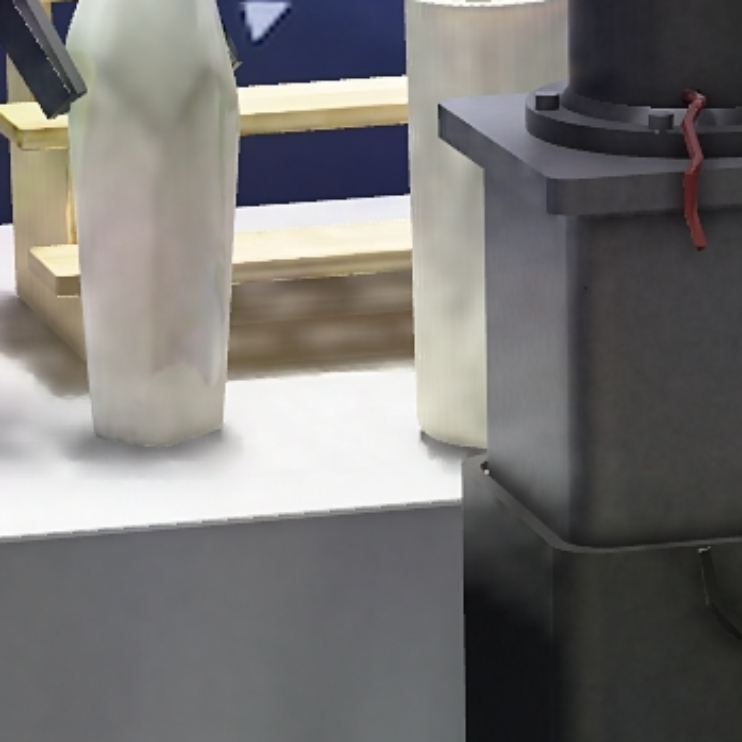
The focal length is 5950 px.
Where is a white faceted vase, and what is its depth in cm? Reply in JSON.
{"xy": [156, 28], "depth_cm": 263.0}
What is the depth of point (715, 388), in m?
2.269
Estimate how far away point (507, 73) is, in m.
2.616
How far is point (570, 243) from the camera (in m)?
2.254
